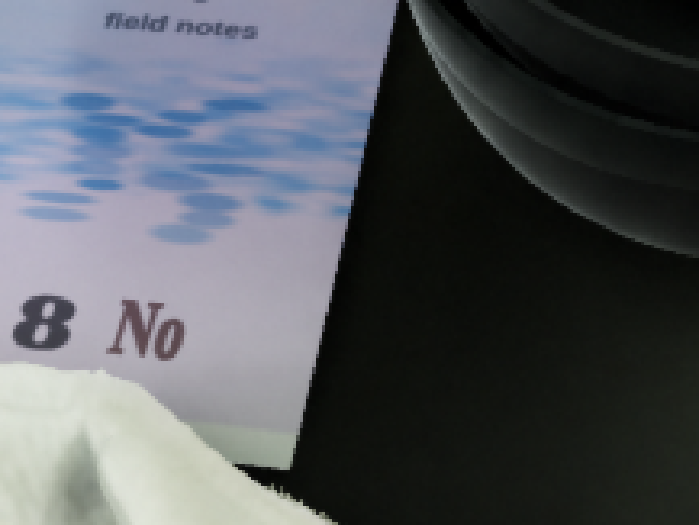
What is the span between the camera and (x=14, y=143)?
48.4cm

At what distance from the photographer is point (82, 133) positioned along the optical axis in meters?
0.483

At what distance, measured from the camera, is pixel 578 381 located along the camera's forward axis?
1.421 ft

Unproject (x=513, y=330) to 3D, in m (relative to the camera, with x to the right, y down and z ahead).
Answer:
(0.037, 0.015, 0.442)

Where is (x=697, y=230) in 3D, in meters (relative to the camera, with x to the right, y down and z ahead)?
(0.071, -0.007, 0.400)

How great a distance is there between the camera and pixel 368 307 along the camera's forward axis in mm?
450

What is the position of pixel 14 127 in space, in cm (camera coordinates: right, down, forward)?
(-8.1, -3.3, 48.6)

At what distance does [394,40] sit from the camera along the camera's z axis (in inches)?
19.45

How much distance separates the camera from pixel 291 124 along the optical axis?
0.479 meters

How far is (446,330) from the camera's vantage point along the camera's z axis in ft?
1.457

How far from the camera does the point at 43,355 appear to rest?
0.448 metres

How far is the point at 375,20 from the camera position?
49.5 cm
